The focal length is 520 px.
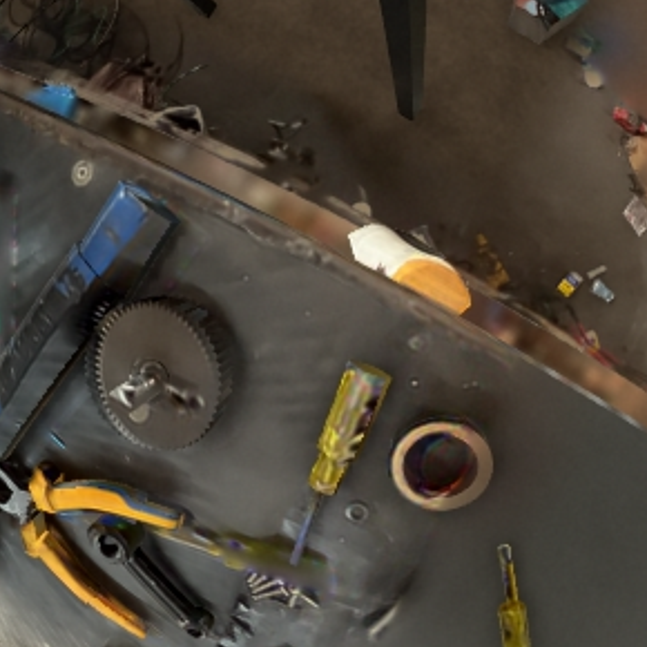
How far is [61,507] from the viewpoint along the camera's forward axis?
276 mm

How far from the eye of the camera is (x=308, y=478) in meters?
0.257

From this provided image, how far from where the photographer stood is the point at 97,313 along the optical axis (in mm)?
247

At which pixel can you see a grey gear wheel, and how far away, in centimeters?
(181, 382), 24.3 centimeters

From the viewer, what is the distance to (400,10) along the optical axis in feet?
1.775

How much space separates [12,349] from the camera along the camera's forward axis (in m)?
0.258

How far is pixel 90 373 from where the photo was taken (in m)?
0.252

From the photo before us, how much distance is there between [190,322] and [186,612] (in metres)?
0.184

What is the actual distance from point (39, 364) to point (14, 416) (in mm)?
43

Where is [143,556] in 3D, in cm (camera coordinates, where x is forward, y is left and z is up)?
(28.0, 11.0, -13.8)

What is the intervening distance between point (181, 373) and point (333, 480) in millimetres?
90

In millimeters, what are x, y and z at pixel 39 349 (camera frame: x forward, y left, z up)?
(252, 153, -12)

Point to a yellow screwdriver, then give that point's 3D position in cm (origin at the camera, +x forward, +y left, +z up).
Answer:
(518,632), at (24.4, -10.9, -17.4)

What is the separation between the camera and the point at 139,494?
0.901 ft

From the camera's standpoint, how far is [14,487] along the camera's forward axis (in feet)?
0.945
